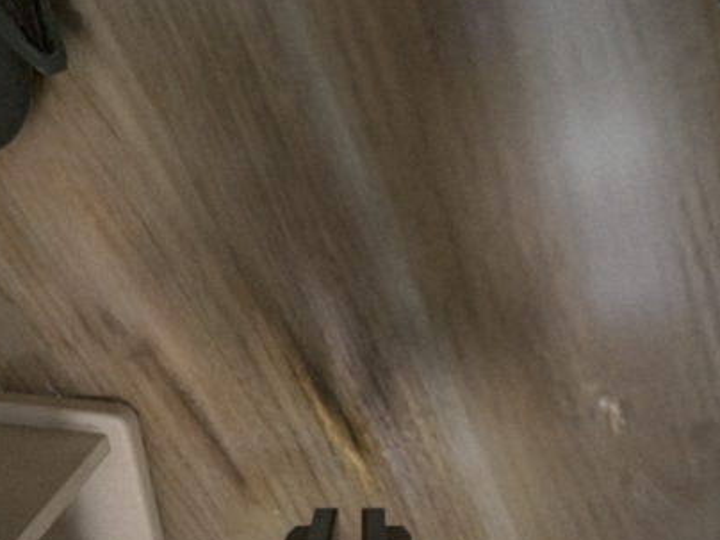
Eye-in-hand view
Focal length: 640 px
### How much distance separates the camera from the spot at pixel (x=73, y=164)?
Options: 32.1 cm | 20.9 cm
20.9 cm

### What depth would a depth sensor at the camera report for the spot at pixel (x=68, y=173)?
Options: 21.1 cm | 11.7 cm | 38.0 cm | 6.5 cm
21.1 cm

### If you stretched a string from the spot at pixel (x=73, y=164) straight to the spot at pixel (x=232, y=407), how long would it be?
Options: 10.0 cm | 18.6 cm
10.0 cm

### Can you tell how far the spot at pixel (x=594, y=22) is from the camera?
Options: 32.3 cm | 16.2 cm | 129.0 cm | 64.6 cm
16.2 cm

### How far is it from the spot at pixel (x=594, y=22) over to the spot at pixel (x=139, y=196)?
Options: 9.1 cm | 3.6 cm | 14.5 cm | 5.7 cm
14.5 cm

